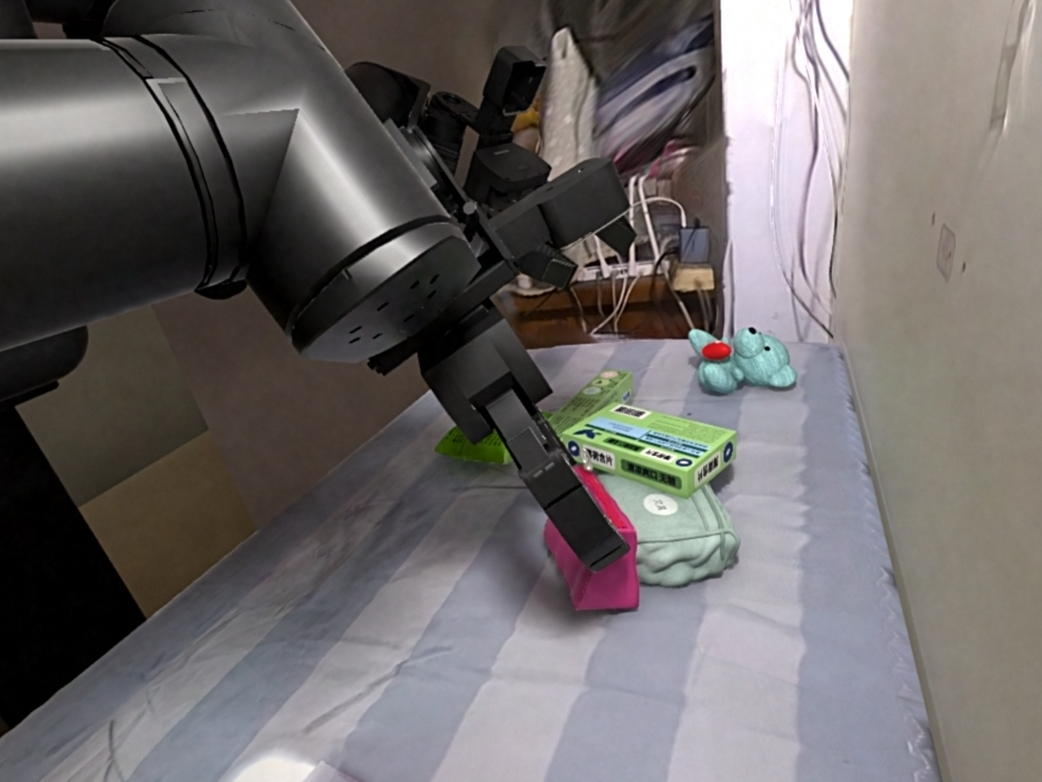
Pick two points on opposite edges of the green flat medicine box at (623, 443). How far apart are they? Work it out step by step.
Real size ≈ 13.3 cm
Endpoints: (566, 430), (724, 468)
Apparent size = √((724 - 566)² + (468 - 430)²) = 163 px
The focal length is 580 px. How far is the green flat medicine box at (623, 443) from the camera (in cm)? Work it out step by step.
Distance = focal length × real size / apparent size = 580 × 13.3 / 163 = 47.3 cm
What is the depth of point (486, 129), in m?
0.563
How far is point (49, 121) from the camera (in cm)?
14.0
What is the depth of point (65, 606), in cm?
60.5
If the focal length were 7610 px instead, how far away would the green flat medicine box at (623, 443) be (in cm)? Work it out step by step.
Distance = focal length × real size / apparent size = 7610 × 13.3 / 163 = 620.9 cm
